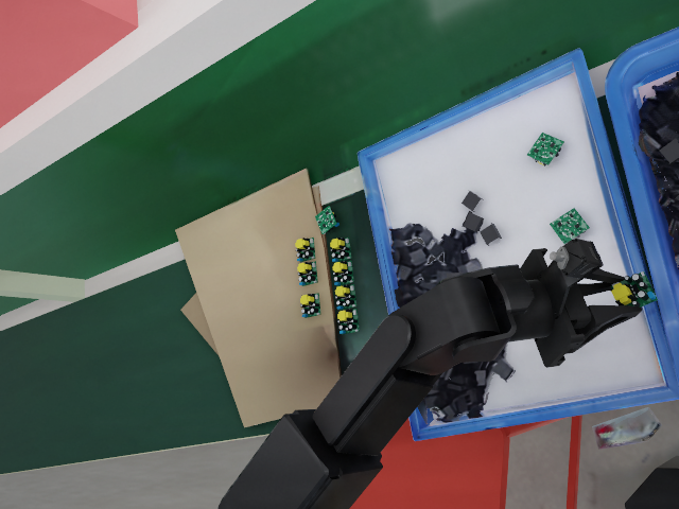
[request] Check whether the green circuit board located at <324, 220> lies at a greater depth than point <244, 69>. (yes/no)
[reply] no
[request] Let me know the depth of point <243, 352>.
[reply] around 1.122 metres
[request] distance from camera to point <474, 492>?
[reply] around 1.117 metres
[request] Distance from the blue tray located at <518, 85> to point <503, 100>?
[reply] around 0.032 metres
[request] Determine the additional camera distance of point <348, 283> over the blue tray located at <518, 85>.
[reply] around 0.165 metres
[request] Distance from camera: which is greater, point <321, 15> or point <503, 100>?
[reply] point <321, 15>
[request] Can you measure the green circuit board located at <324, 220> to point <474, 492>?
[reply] around 0.531 metres
